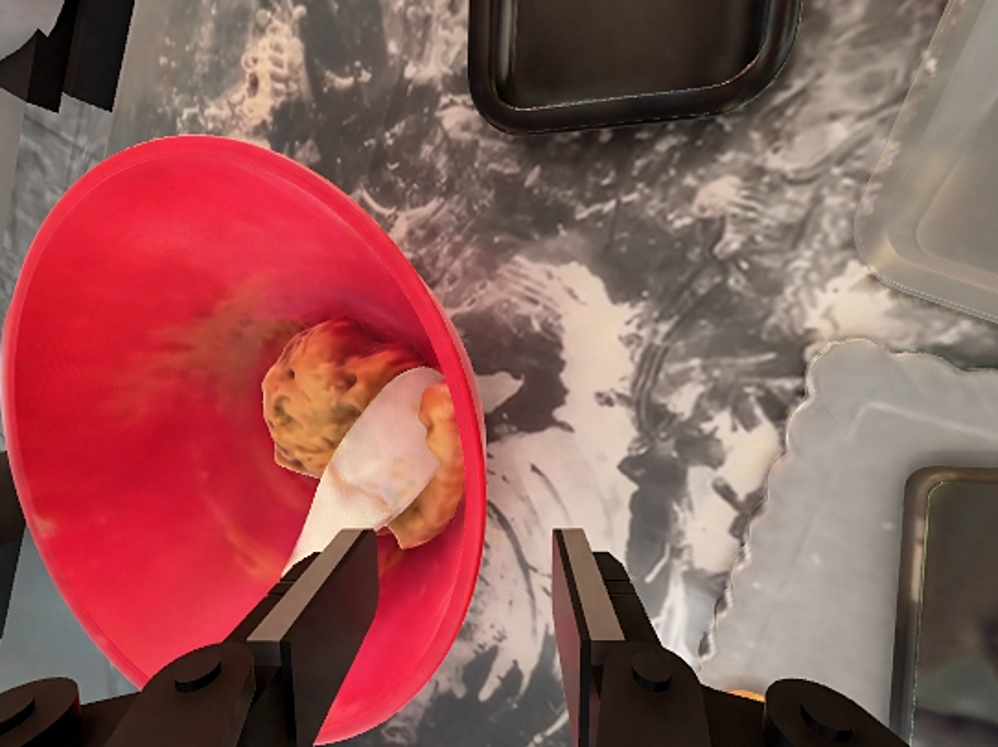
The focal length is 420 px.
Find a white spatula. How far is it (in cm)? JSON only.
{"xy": [378, 470], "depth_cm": 19.8}
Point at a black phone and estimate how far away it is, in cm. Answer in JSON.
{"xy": [986, 672], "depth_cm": 16.8}
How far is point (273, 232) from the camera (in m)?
0.215
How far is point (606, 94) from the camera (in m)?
0.196
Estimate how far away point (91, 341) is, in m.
0.220
